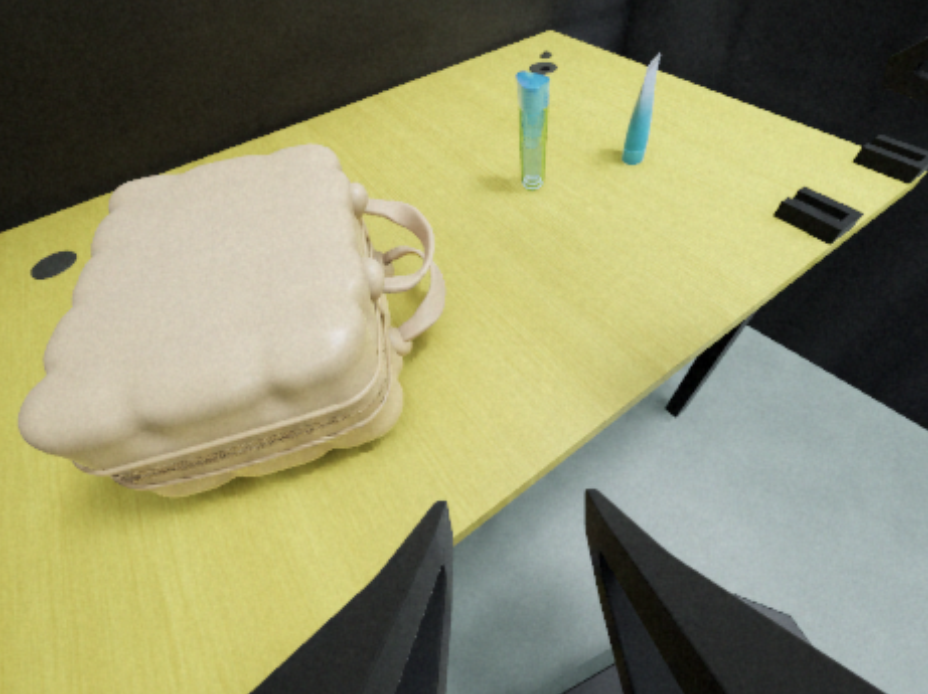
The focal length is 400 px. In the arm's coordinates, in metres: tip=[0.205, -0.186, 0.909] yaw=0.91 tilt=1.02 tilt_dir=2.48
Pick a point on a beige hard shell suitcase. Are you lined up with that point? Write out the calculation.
Beige hard shell suitcase: pixel (220, 280)
Going straight down, the gripper lands at: (525, 615)
Offset right in the picture ≈ -0.207 m
Offset up in the picture ≈ 0.204 m
Picture right, in the arm's axes = (cos(yaw), sin(yaw)) = (cos(0.91), sin(0.91)) = (0.614, 0.790)
Picture up, in the arm's axes = (-sin(yaw), cos(yaw)) = (-0.790, 0.614)
Move = offset right × picture right + offset up × picture up = -0.207 × (0.614, 0.790) + 0.204 × (-0.790, 0.614) = (-0.288, -0.038) m
Goal = tip + move = (0.205, -0.186) + (-0.288, -0.038) = (-0.083, -0.224) m
Distance to move = √((-0.288)² + (-0.038)²) = 0.290 m
Lined up (within 0.02 m)? 0.290 ≥ 0.02, so no
